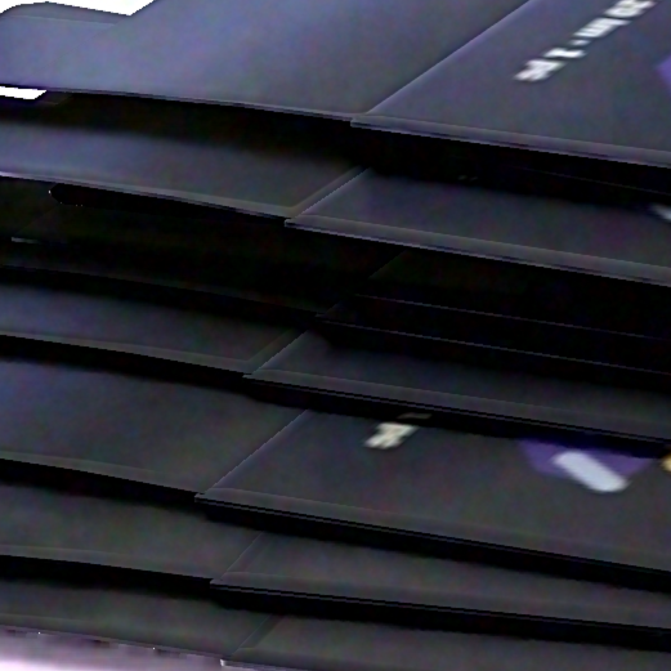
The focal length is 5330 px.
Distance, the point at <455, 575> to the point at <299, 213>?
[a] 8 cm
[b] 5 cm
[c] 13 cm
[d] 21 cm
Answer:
b
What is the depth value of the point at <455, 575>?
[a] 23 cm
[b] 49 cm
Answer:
b
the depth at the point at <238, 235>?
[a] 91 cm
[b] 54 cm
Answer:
b
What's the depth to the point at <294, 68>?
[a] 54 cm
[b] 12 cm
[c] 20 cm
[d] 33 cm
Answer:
a
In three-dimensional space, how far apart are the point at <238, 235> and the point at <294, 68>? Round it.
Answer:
2 cm
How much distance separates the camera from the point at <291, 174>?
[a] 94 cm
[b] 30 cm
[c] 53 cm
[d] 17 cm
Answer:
c
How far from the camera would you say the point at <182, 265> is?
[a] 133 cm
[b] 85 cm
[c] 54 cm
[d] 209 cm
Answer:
c
